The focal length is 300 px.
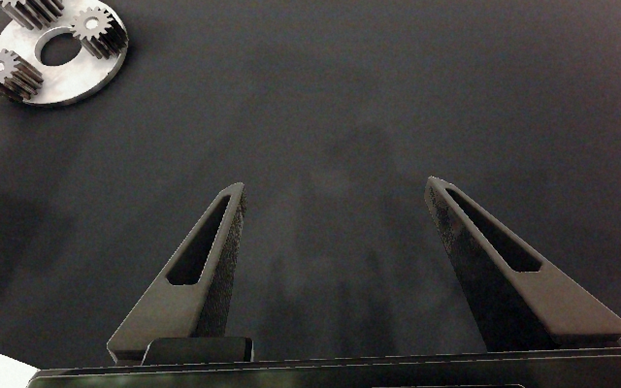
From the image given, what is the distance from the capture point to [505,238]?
0.291 ft

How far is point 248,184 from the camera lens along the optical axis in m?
0.280

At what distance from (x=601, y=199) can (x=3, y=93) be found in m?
0.566

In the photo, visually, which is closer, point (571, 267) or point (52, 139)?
point (571, 267)

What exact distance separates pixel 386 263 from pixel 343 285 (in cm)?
4.2

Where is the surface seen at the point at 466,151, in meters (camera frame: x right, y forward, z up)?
(0.149, 0.287, 0.040)

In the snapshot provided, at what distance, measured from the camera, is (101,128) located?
0.298 metres

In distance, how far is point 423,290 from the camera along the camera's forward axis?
0.252m

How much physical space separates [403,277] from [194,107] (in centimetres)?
25.7

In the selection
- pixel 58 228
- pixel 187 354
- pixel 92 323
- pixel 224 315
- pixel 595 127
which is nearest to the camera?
pixel 187 354

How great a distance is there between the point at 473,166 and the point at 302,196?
16.3 centimetres

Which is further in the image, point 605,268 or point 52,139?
point 52,139

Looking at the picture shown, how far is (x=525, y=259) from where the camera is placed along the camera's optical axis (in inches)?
3.23

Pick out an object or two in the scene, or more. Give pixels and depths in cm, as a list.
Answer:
- gear [109, 44]: 30.2 cm

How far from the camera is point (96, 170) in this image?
286mm

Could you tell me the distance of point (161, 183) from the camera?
0.281 m

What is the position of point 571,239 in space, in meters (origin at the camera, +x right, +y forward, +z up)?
(0.228, 0.263, -0.039)

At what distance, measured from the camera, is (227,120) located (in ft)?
0.981
